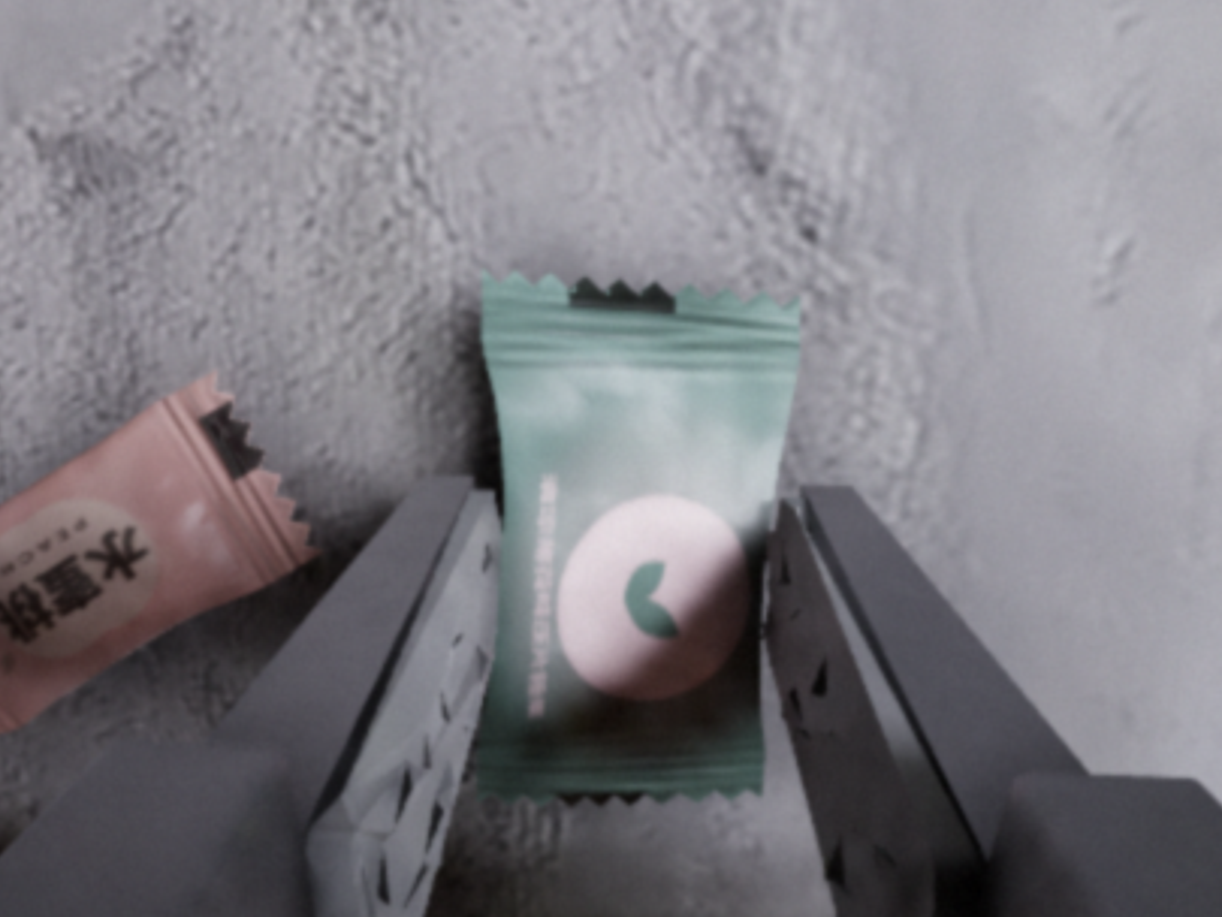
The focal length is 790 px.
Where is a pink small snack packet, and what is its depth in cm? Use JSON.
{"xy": [1, 656], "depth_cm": 8.7}
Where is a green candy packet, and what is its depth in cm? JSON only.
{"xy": [604, 502], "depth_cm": 6.8}
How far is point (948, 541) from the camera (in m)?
0.084
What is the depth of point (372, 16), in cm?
7.7
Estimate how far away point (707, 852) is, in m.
0.092
